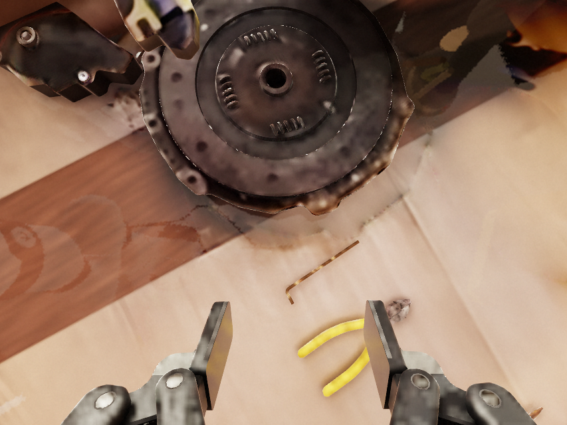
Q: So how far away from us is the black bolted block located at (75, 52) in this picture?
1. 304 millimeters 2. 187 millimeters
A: 1
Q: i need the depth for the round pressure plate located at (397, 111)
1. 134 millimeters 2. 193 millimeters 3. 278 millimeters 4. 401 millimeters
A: 3
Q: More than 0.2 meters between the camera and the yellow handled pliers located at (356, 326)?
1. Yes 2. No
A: 1
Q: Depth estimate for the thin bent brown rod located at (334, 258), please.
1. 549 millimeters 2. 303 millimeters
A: 2
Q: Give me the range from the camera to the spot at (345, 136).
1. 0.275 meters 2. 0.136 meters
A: 1
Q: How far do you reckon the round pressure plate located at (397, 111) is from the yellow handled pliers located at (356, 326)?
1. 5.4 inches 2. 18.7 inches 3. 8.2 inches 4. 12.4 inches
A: 3
